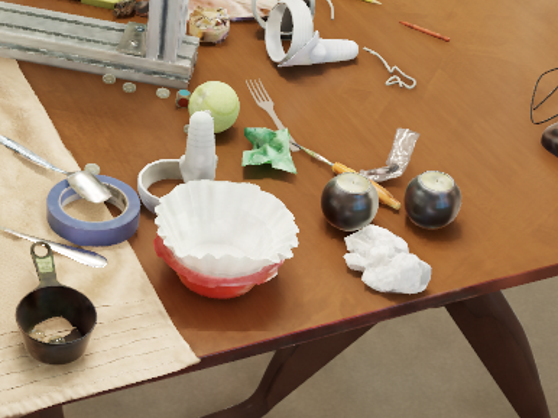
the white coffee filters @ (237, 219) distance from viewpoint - 1.52 m.
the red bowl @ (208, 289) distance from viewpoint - 1.45 m.
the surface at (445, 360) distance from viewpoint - 2.55 m.
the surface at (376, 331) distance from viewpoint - 2.59 m.
